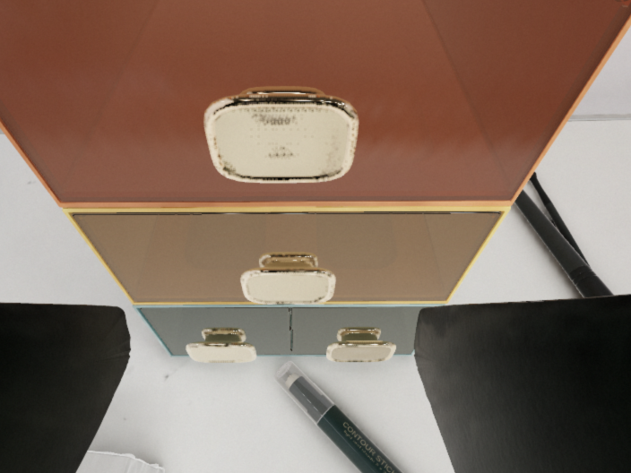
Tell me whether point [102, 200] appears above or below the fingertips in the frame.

above

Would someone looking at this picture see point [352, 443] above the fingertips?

no

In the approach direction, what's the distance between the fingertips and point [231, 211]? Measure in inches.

2.5

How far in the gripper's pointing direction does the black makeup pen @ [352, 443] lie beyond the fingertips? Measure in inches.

2.3

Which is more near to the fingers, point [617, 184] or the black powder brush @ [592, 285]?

black powder brush @ [592, 285]

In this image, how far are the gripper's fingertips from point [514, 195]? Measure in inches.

4.0

